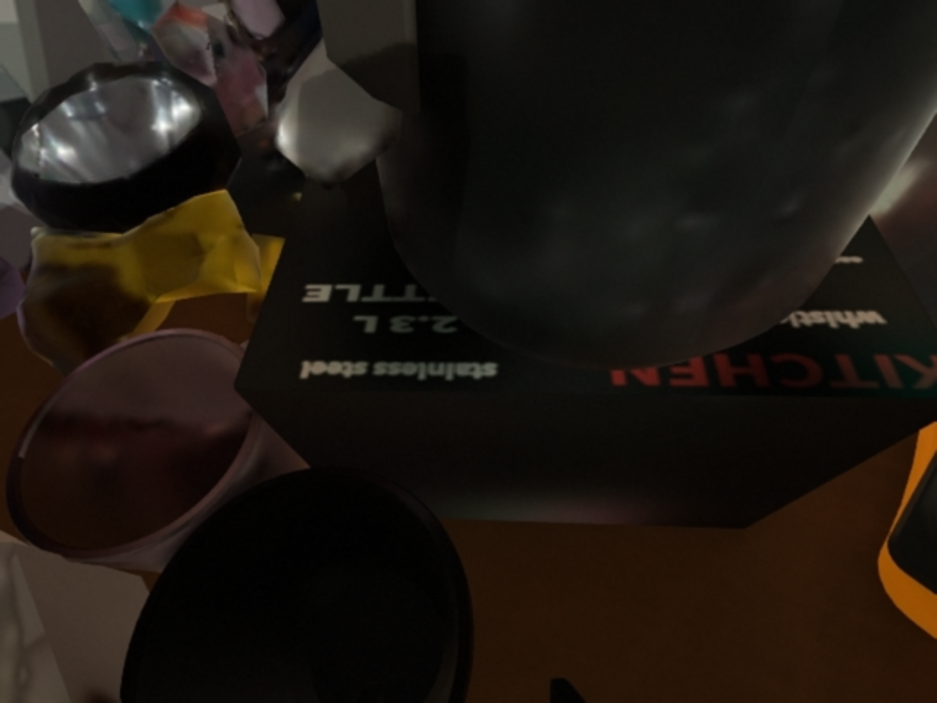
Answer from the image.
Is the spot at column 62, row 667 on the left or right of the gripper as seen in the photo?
left
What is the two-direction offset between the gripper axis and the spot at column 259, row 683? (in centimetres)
7.4 centimetres left, then 6.1 centimetres down
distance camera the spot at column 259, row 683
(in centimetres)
17.3 centimetres
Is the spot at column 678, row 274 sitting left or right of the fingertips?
right
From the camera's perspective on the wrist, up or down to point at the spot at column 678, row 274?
up
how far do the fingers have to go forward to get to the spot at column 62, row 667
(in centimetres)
1.8 centimetres
